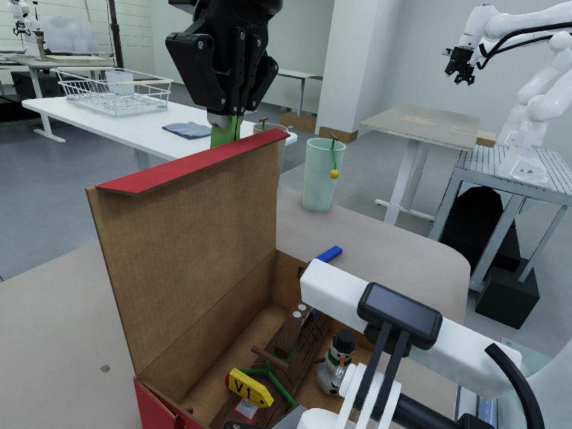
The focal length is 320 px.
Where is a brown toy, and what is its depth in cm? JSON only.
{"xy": [287, 332], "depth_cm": 33.9}
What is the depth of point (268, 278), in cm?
44.5
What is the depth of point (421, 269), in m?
0.599
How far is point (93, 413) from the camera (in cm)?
32.1
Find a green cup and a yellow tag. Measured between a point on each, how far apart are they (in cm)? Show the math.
Green cup: at (320, 166), depth ≈ 69.1 cm
Yellow tag: at (247, 407), depth ≈ 28.5 cm
Offset across the image ≈ 30.0 cm
Depth offset = 69.1 - 28.5 = 40.6 cm
Total distance = √(offset across the image² + depth offset²) = √(30.0² + 40.6²) = 50.5 cm
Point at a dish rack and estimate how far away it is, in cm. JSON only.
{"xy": [121, 101], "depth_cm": 145.4}
